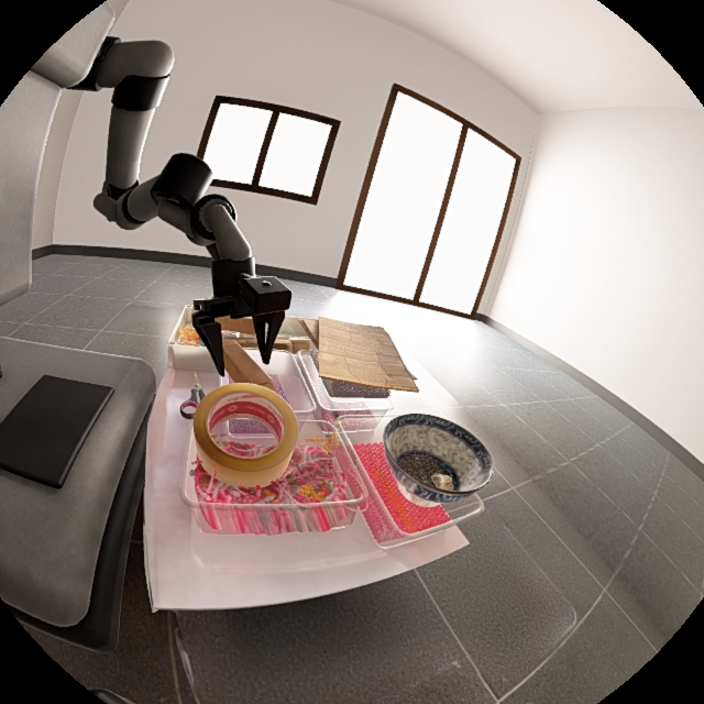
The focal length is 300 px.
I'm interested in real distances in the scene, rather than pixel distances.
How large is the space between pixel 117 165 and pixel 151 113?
107 millimetres

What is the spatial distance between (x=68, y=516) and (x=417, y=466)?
0.372 meters

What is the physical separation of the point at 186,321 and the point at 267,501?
492 mm

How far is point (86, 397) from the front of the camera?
0.968ft

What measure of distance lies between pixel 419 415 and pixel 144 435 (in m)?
0.438

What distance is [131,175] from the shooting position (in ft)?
1.168

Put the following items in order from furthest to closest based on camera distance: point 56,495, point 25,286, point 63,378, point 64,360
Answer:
point 64,360, point 63,378, point 25,286, point 56,495

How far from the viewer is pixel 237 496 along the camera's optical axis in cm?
22.6

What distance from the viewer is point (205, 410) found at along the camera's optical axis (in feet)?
0.834

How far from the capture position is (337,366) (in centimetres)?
35.0

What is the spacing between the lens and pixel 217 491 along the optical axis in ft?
0.752

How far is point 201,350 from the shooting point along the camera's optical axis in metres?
0.449

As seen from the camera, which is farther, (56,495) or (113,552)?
(113,552)

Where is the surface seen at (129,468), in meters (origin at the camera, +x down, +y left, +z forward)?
(0.172, 0.329, 0.326)

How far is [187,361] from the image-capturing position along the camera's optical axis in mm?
448

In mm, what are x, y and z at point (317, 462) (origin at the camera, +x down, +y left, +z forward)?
(128, 40, 324)

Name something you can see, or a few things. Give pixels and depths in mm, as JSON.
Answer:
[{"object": "clear tape roll", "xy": [265, 404], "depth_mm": 298}]

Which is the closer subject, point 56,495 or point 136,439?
point 56,495
